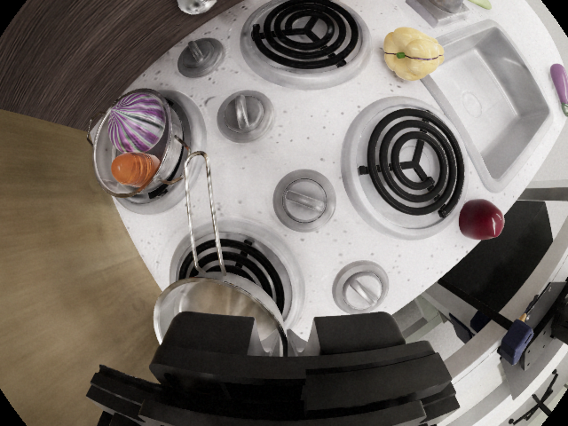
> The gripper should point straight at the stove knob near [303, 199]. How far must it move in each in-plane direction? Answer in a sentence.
Jog 0.6 in right and 3.1 in up.
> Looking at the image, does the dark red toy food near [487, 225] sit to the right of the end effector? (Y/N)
Y
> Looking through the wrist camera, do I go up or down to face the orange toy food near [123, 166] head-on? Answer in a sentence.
Head up to aim at the orange toy food near [123, 166].
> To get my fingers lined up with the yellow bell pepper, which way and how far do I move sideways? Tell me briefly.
4.4 in right, more or less.
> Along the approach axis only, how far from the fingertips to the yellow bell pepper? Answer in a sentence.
That'd be 2.9 in.
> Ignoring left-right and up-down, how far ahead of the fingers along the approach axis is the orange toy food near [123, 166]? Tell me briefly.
1.1 in.
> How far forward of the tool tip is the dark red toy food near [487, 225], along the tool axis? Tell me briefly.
Approximately 1.1 in.
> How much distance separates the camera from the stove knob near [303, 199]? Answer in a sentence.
The stove knob near [303, 199] sits about 6.8 in away.
